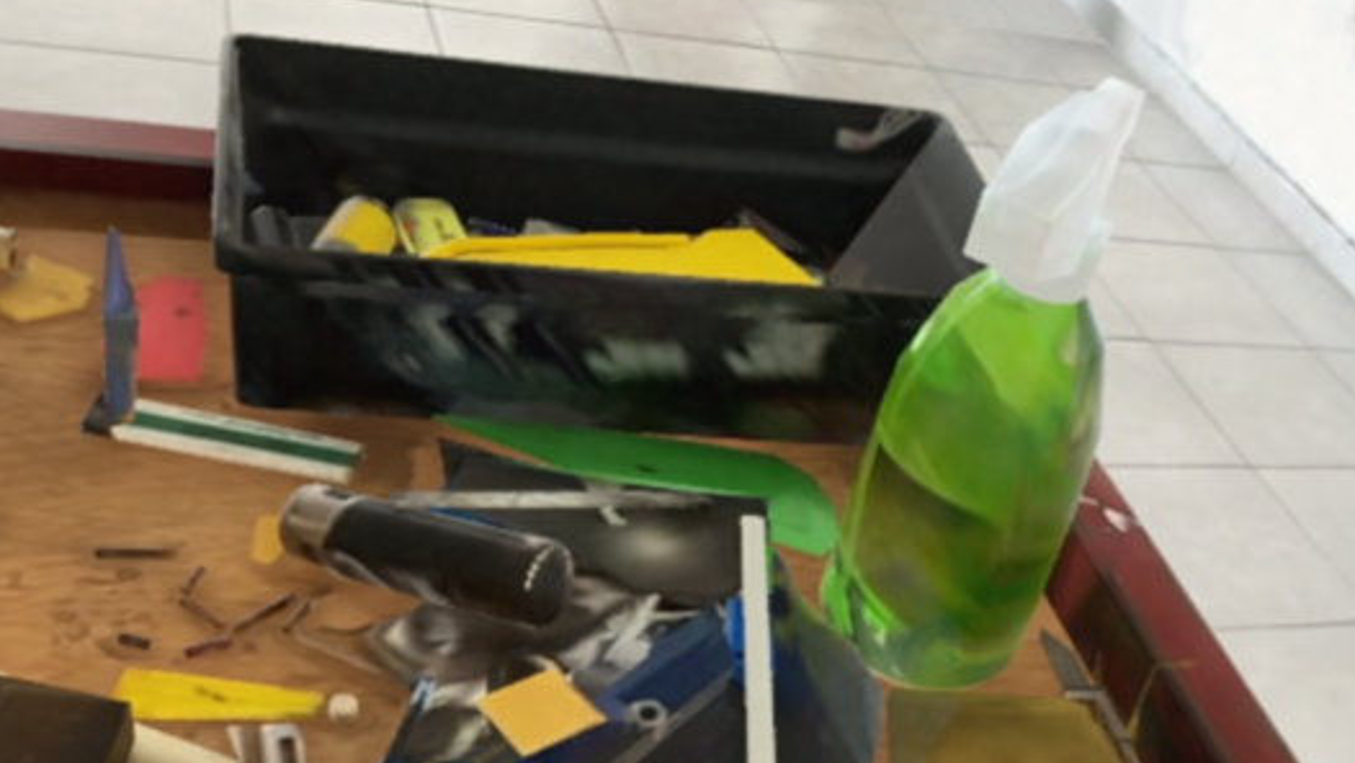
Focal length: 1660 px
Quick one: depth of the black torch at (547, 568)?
Roughly 51.1 cm.
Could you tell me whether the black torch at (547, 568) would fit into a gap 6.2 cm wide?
Yep
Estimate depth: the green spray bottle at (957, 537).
54.1 cm, roughly.
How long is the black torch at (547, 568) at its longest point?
That's around 10.0 cm.
